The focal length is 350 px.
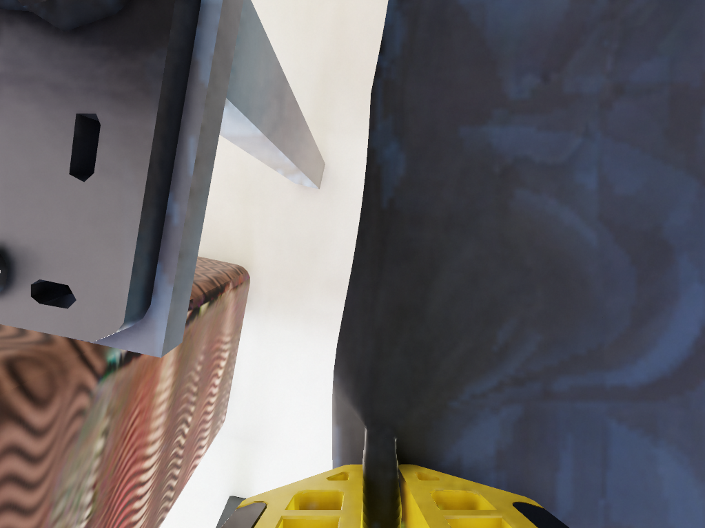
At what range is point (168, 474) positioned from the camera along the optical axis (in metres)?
0.377

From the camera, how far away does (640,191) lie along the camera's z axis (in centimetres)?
10.3

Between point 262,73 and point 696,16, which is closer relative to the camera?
point 696,16

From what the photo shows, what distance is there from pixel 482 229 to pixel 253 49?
5.14 inches

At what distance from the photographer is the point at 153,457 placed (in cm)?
32.9

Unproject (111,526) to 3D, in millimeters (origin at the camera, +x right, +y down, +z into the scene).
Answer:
(-190, 207, 277)

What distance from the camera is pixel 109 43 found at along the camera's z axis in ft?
0.247

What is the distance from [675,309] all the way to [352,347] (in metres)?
0.095

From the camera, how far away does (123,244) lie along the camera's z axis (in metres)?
0.081

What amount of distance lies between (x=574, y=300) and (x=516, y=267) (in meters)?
0.019

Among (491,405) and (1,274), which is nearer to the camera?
(1,274)

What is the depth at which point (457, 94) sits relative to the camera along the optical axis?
121 millimetres

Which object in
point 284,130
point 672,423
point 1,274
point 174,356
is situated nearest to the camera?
point 1,274

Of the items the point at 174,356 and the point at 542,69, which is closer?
the point at 542,69

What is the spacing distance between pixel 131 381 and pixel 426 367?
9.85 inches

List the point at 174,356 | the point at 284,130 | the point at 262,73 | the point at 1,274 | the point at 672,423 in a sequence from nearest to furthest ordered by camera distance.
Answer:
the point at 1,274 < the point at 672,423 < the point at 262,73 < the point at 284,130 < the point at 174,356

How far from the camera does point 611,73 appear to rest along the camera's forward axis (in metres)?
0.104

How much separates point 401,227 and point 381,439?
2.69 inches

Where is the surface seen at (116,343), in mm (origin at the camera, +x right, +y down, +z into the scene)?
(-63, 21, 94)

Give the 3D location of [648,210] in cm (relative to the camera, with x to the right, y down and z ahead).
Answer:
(8.6, -1.5, 10.2)

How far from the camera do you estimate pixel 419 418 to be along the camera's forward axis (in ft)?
0.324

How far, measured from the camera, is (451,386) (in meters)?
0.103

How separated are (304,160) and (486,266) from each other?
29.3cm
